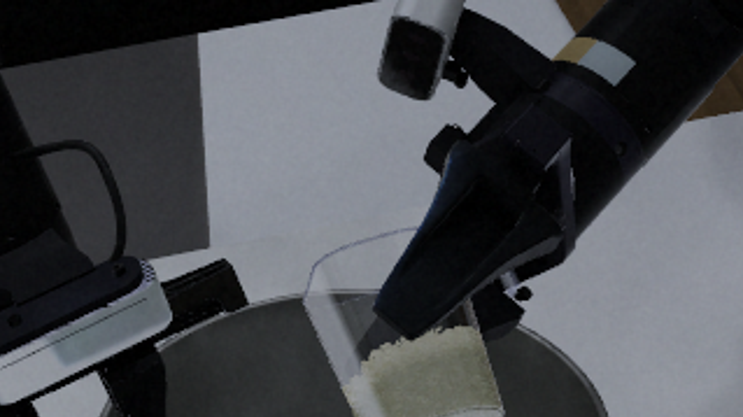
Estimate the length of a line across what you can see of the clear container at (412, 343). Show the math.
Actual span ≈ 6.2 cm
Opposite edges: (337, 378), (474, 315)
Span in pixels = √((474 − 337)² + (378 − 315)²) = 151 px
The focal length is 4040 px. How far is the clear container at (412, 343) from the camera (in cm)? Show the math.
Distance = focal length × actual span / span in pixels = 4040 × 6.2 / 151 = 165.9 cm
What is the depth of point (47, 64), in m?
2.300
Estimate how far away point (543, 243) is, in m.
1.567
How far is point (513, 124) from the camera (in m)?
1.549
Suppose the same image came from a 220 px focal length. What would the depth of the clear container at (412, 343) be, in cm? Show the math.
Distance = focal length × actual span / span in pixels = 220 × 6.2 / 151 = 9.0 cm
